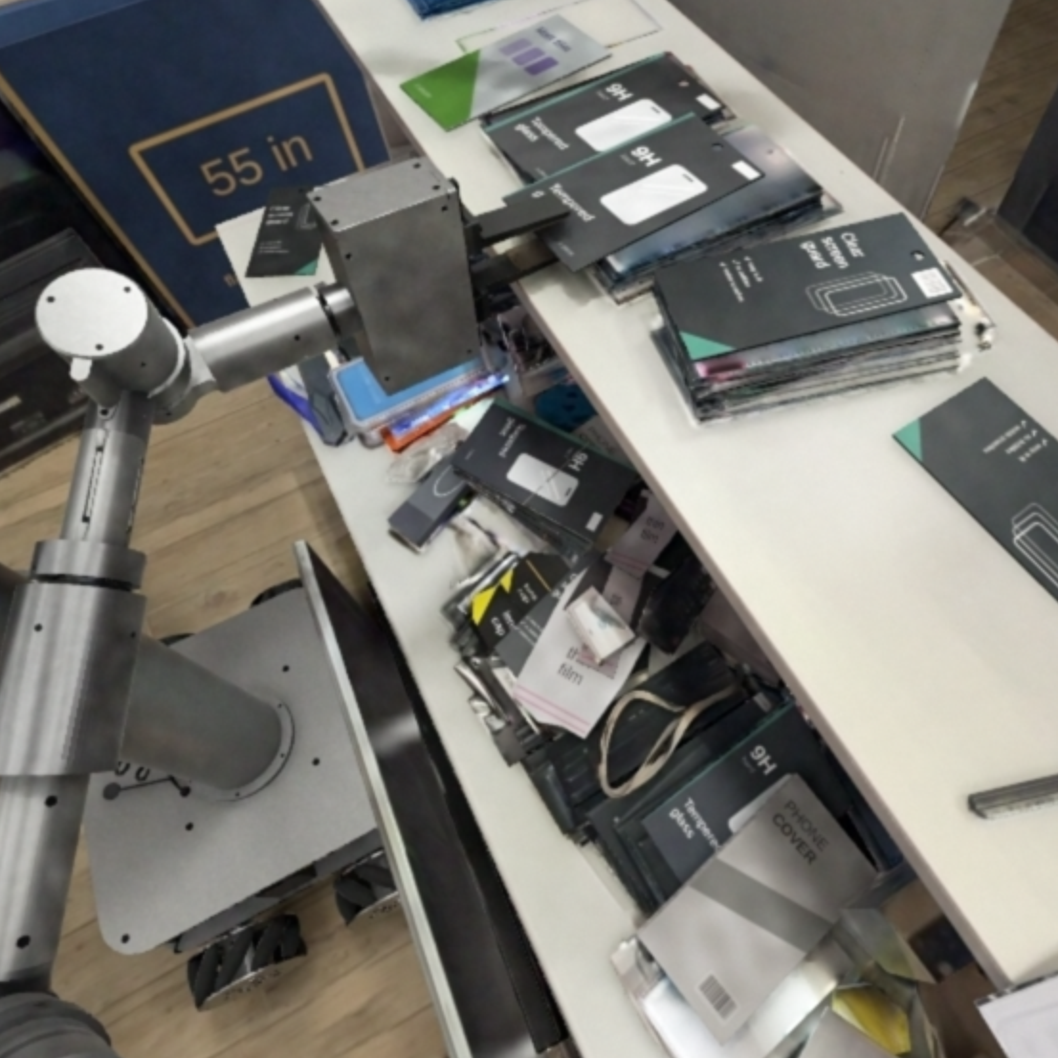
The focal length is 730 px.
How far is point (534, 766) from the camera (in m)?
0.69
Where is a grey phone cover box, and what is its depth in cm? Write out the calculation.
Position in the image: (741, 936)
Endpoints: (679, 989), (841, 826)
Size in pixels = √((841 − 679)² + (989 − 826)²) = 230 px
True size ≈ 18.4 cm
Depth = focal length × true size / size in pixels = 730 × 18.4 / 230 = 58.4 cm
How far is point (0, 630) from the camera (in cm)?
72.4
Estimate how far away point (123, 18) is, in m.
1.41
